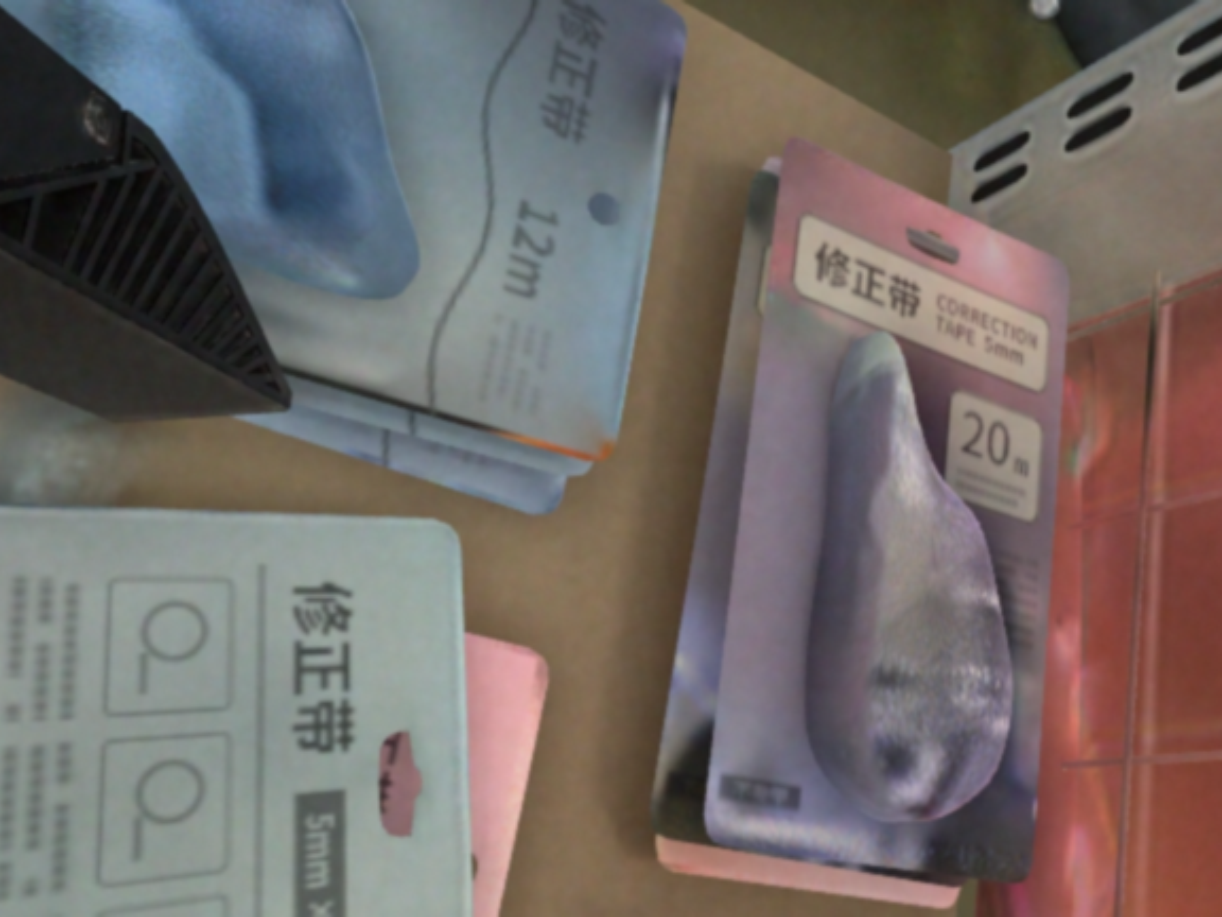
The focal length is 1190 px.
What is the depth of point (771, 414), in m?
0.244
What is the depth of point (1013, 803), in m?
0.261
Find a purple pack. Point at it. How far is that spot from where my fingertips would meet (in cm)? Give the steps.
Where the fingertips would meet: at (253, 764), depth ≈ 18.4 cm
Purple pack: at (839, 746), depth ≈ 22.6 cm
Forward = object depth - fingertip depth = 22.6 - 18.4 = 4.2 cm
Right of the fingertips ≈ 9.2 cm
Down from the fingertips ≈ 0.7 cm
Straight-line distance = √(forward² + right² + down²) = √(4.2² + 9.2² + 0.7²) = 10.1 cm
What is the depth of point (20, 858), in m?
0.160
